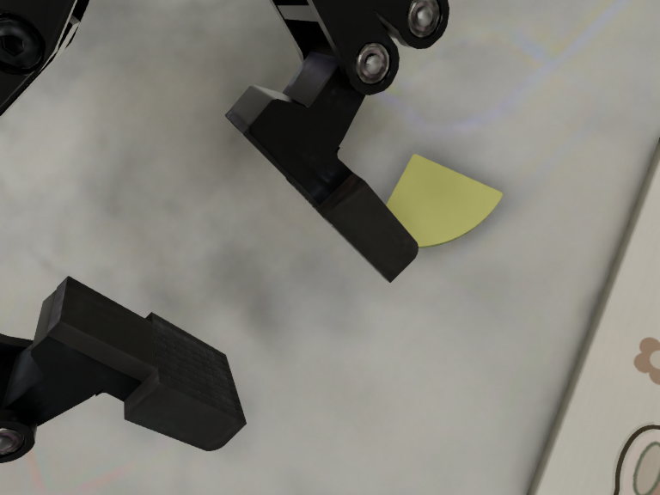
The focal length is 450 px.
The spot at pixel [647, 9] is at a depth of 0.12 m.
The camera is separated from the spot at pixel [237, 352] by 0.13 m.
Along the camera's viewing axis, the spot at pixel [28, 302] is 0.14 m out.
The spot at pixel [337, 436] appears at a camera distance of 0.12 m.
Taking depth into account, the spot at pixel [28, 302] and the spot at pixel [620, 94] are 0.18 m apart.
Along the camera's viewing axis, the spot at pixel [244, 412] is 0.12 m out.
